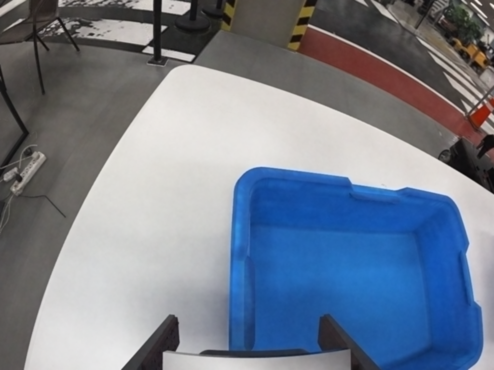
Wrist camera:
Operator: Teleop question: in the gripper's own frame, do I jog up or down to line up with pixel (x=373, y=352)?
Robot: down
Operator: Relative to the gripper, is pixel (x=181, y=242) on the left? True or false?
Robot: true
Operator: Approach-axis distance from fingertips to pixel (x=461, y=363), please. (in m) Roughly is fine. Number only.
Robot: 0.04
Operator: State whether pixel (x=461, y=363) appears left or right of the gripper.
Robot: right
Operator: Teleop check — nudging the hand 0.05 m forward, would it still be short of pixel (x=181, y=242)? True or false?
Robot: true
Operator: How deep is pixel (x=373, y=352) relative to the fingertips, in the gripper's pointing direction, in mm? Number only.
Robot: 102
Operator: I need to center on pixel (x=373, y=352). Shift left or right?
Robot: right
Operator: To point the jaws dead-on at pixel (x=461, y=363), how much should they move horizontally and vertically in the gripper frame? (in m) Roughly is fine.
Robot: right: 0.25, down: 0.12
